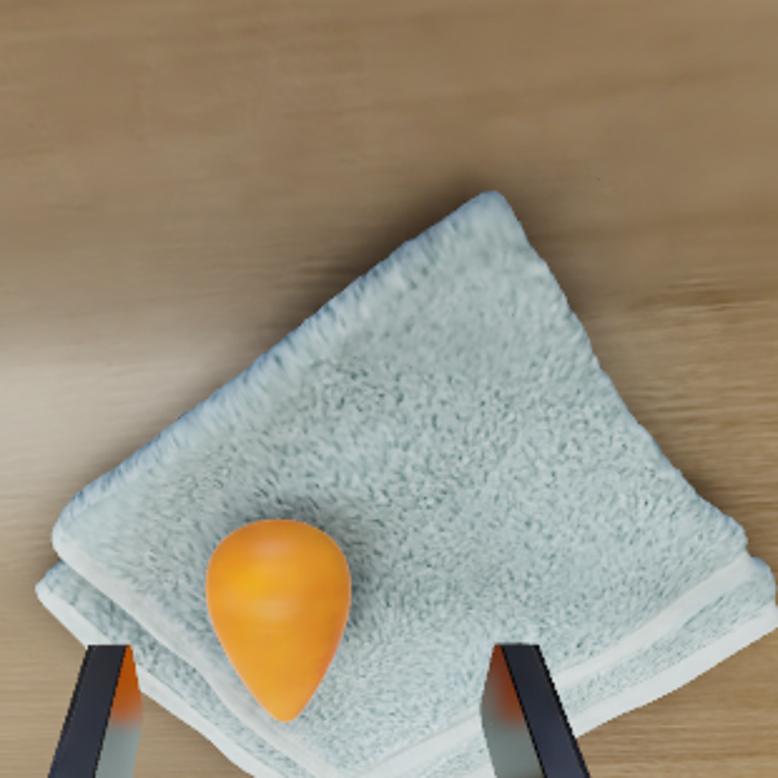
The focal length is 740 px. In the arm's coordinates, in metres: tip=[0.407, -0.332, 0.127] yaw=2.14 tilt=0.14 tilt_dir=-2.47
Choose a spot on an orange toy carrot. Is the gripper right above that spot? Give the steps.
Orange toy carrot: pixel (279, 628)
Spot straight below the gripper: (306, 486)
Error right in the picture ~ -0.007 m
Error up in the picture ~ -0.030 m
Picture right, in the arm's axes = (cos(yaw), sin(yaw)) = (cos(2.14), sin(2.14)) = (-0.539, 0.842)
Picture up, in the arm's axes = (-sin(yaw), cos(yaw)) = (-0.842, -0.539)
Move = error right * picture right + error up * picture up = -0.007 * (-0.539, 0.842) + (-0.030) * (-0.842, -0.539) = (0.029, 0.010) m
Target = tip + move = (0.407, -0.332) + (0.029, 0.010) = (0.436, -0.322) m
Length of the move = sqrt(0.029**2 + 0.010**2) = 0.031 m
Lined up (within 0.02 m)? 0.031 >= 0.02, so no
